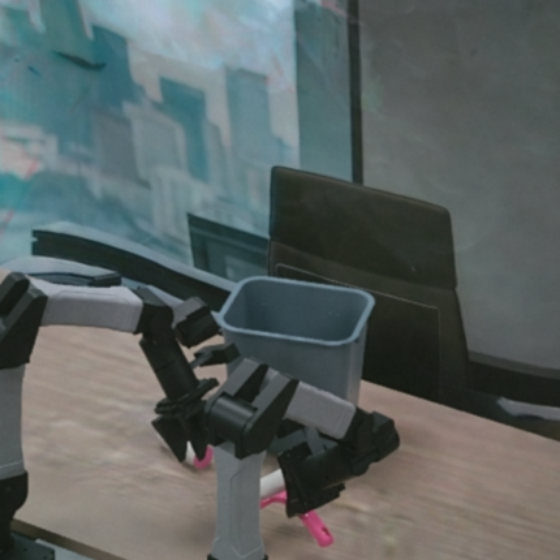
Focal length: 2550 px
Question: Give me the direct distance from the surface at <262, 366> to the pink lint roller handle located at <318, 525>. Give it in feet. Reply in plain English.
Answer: Estimated: 1.3 ft.

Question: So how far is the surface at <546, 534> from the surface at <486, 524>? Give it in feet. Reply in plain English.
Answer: Approximately 0.3 ft.

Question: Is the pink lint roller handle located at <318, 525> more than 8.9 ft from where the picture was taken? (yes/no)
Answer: yes

